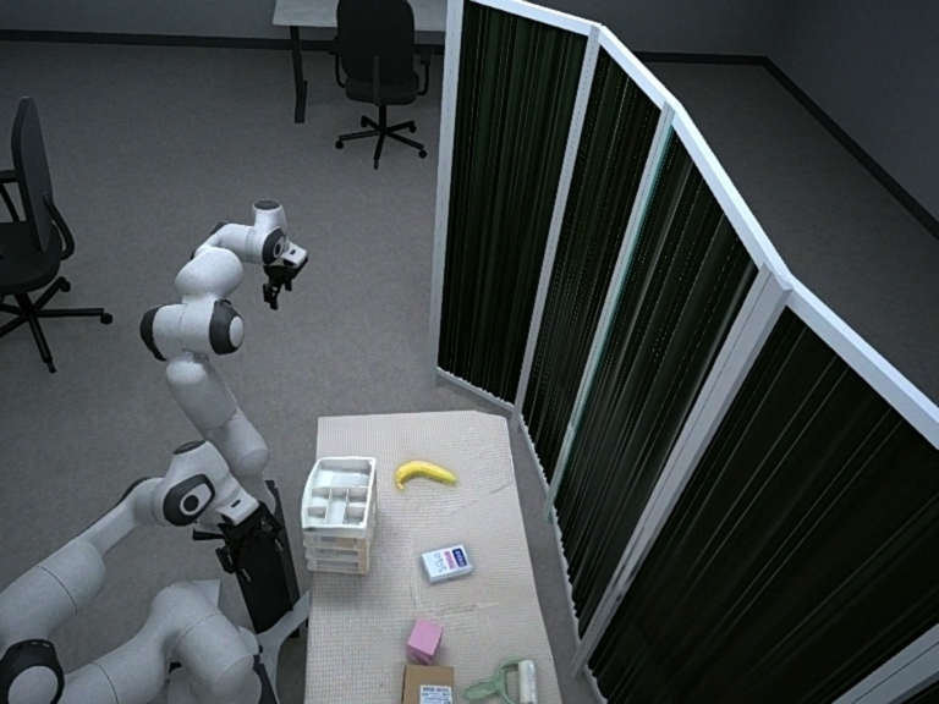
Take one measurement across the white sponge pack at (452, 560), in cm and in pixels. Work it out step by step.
True span ≈ 14.1 cm
Edge pixels: (420, 570), (470, 556)
Span in pixels = √((470 − 420)² + (570 − 556)²) = 52 px
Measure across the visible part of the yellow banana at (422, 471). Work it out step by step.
True span ≈ 15.2 cm
Edge pixels: (396, 472), (447, 471)
Span in pixels = √((447 − 396)² + (472 − 471)²) = 51 px
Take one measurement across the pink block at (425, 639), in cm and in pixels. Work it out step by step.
True span ≈ 9.9 cm
Edge pixels: (416, 661), (432, 623)
Span in pixels = √((432 − 416)² + (661 − 623)²) = 41 px
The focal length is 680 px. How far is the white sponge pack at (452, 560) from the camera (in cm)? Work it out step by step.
Depth = focal length × true span / span in pixels = 680 × 14.1 / 52 = 184.4 cm
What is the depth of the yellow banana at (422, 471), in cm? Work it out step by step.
Depth = focal length × true span / span in pixels = 680 × 15.2 / 51 = 202.7 cm
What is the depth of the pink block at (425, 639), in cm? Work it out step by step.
Depth = focal length × true span / span in pixels = 680 × 9.9 / 41 = 164.2 cm
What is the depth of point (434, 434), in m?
2.18
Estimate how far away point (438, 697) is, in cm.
156.9
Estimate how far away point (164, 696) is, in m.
1.56
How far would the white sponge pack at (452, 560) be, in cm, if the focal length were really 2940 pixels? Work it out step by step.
Depth = focal length × true span / span in pixels = 2940 × 14.1 / 52 = 797.2 cm
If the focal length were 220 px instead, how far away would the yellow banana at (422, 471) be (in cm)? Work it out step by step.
Depth = focal length × true span / span in pixels = 220 × 15.2 / 51 = 65.6 cm
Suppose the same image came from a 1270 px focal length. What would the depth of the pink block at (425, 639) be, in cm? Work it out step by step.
Depth = focal length × true span / span in pixels = 1270 × 9.9 / 41 = 306.7 cm
